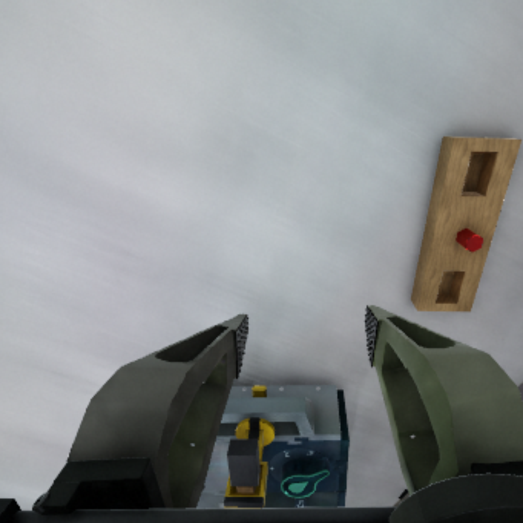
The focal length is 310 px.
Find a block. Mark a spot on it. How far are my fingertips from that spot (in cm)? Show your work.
Where the fingertips would meet: at (306, 320), depth: about 15.1 cm
Block: at (479, 187), depth: about 31.6 cm
Ahead = object depth - fingertip depth = 31.6 - 15.1 = 16.5 cm
Right of the fingertips: about 17.7 cm
Down from the fingertips: about -10.4 cm
Total distance = sqrt(ahead^2 + right^2 + down^2) = sqrt(16.5^2 + 17.7^2 + (-10.4)^2) = 26.3 cm
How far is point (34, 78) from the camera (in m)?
0.283
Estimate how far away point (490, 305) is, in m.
0.391
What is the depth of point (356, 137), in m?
0.306
